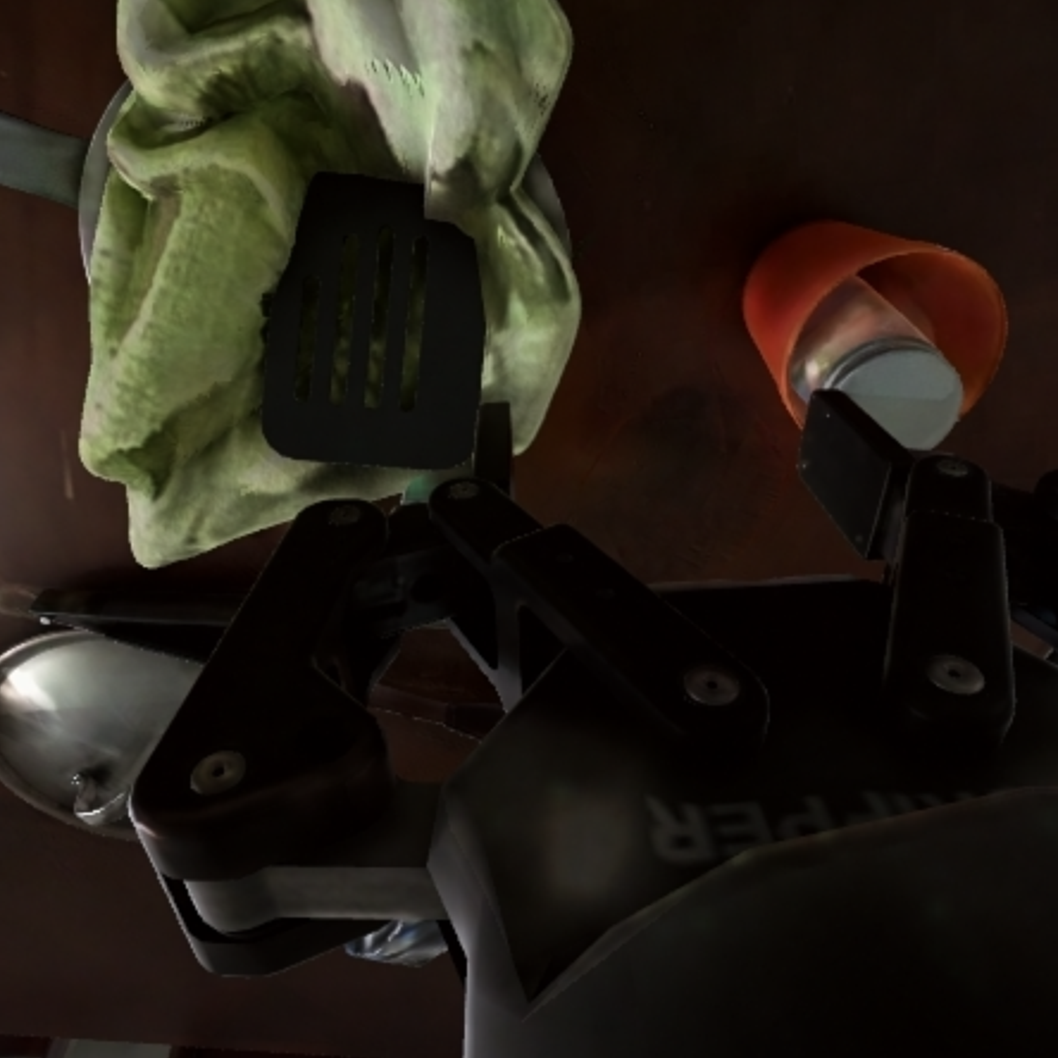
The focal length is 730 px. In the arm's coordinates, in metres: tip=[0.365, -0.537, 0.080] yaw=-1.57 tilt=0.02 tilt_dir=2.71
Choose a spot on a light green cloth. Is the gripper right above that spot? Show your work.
Light green cloth: at (313, 48)
Spot straight below the gripper: (587, 251)
Offset right in the picture ≈ -0.080 m
Offset up in the picture ≈ 0.076 m
Picture right, in the arm's axes = (cos(yaw), sin(yaw)) = (cos(-1.57), sin(-1.57)) = (0.001, -1.000)
Picture up, in the arm's axes = (-sin(yaw), cos(yaw)) = (1.000, 0.001)
Move = offset right × picture right + offset up × picture up = -0.080 × (0.001, -1.000) + 0.076 × (1.000, 0.001) = (0.076, 0.080) m
New position = tip + move = (0.365, -0.537) + (0.076, 0.080) = (0.441, -0.457) m
Distance to move = √(0.076² + 0.080²) = 0.110 m
Lined up (within 0.02 m)? 0.110 ≥ 0.02, so no
